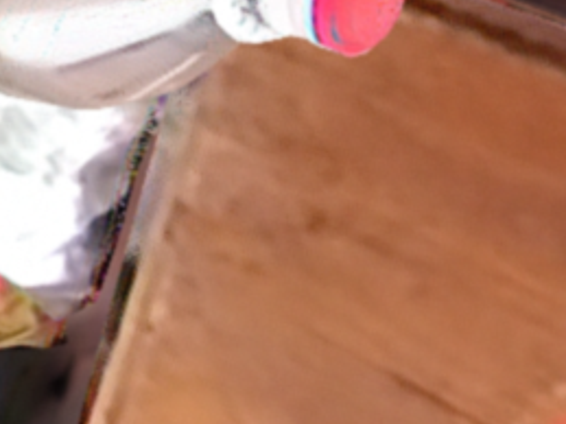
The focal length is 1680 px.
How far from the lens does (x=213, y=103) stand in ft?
2.521

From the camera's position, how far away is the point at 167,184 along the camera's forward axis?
2.576 ft

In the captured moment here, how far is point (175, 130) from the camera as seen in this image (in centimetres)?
78.1

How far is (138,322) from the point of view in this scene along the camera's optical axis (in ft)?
2.617

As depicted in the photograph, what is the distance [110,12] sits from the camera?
0.596 m

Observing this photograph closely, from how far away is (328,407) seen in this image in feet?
2.424

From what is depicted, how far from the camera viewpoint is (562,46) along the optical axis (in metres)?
0.667

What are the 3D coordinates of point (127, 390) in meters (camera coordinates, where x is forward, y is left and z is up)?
(0.803, 0.074, -0.085)

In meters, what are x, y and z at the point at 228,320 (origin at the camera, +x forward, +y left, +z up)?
(0.769, 0.025, -0.049)

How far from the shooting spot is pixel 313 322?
29.23 inches

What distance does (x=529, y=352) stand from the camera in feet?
2.235
